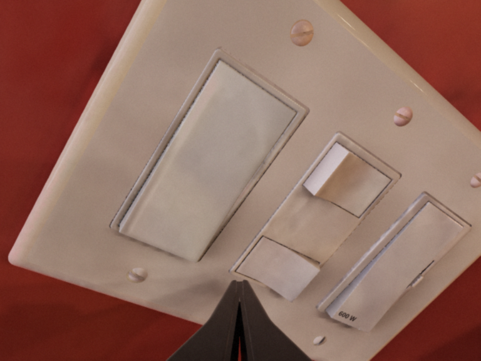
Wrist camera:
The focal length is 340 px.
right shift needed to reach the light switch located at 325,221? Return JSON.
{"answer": true}
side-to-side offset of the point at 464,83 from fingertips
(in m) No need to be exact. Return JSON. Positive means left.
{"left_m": -0.08}
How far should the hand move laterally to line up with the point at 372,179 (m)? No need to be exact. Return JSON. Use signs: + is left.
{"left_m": -0.05}
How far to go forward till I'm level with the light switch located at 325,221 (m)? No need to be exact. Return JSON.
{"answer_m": 0.02}
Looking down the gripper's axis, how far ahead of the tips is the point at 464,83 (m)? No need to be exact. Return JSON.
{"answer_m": 0.05}
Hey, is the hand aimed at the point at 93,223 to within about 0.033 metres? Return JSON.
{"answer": false}
